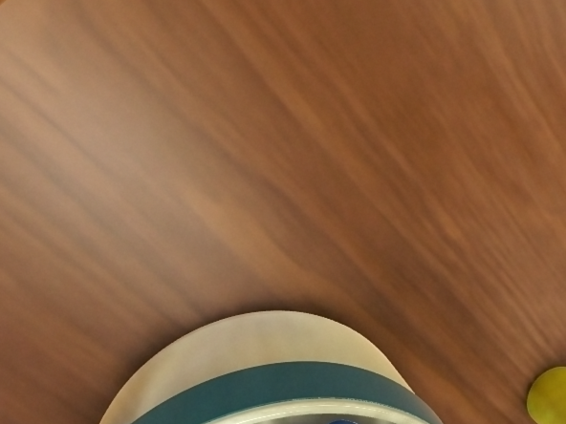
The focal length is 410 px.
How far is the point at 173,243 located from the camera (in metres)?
0.14

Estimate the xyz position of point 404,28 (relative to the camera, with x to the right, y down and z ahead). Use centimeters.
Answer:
(4.3, -6.5, 13.9)

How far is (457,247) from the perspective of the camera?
16.3 centimetres

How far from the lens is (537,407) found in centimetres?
18.0

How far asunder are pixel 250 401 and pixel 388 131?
3.91 inches

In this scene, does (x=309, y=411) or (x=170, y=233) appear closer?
(x=309, y=411)

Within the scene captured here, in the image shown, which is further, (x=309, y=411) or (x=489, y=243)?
(x=489, y=243)

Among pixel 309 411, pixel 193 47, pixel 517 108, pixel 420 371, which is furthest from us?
pixel 420 371

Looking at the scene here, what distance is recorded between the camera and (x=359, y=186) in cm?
15.1

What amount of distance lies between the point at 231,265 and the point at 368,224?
0.05 m

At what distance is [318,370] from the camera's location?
0.363 ft

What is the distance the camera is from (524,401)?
18.8cm

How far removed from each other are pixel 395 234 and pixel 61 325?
121 mm

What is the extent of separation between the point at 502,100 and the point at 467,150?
2.4 centimetres

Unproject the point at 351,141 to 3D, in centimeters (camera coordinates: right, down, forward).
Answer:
(2.5, -2.6, 14.6)

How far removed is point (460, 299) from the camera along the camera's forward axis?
169mm

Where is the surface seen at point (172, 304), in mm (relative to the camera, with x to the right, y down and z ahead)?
(-38, 32, 151)

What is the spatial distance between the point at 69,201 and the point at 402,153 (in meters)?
0.11

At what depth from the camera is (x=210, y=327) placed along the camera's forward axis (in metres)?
0.14

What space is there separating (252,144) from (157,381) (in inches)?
3.07

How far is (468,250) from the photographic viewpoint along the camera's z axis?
0.539 ft

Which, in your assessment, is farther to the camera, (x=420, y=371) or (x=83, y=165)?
(x=420, y=371)

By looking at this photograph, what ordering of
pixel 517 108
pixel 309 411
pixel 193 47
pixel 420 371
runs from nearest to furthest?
pixel 309 411 < pixel 193 47 < pixel 517 108 < pixel 420 371
